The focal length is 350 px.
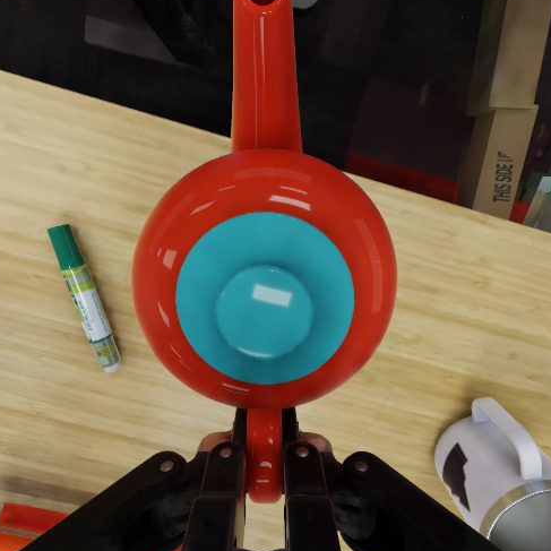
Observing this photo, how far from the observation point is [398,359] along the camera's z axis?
32.7 cm

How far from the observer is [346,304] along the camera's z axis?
4.34 inches

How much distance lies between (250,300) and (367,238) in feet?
0.144

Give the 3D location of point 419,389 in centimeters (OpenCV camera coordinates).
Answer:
(13.5, 10.8, 33.5)

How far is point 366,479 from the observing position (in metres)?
0.108

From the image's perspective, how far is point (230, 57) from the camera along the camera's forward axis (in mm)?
987

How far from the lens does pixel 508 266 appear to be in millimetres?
307

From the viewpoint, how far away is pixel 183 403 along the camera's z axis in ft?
1.107

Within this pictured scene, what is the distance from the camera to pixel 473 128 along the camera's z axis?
1118 mm

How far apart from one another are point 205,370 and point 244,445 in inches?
1.25

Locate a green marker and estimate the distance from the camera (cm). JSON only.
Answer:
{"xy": [103, 332], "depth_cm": 30.3}

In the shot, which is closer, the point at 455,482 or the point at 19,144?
the point at 19,144

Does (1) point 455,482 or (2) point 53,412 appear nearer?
(1) point 455,482

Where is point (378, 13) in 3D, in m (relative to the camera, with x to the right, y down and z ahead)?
(0.303, -0.770, 1.036)

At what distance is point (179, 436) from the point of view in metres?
0.346

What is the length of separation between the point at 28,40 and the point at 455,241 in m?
1.349

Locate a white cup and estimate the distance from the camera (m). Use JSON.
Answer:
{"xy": [497, 507], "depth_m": 0.258}

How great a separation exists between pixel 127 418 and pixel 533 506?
377 mm

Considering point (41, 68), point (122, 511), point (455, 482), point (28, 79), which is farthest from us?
point (41, 68)
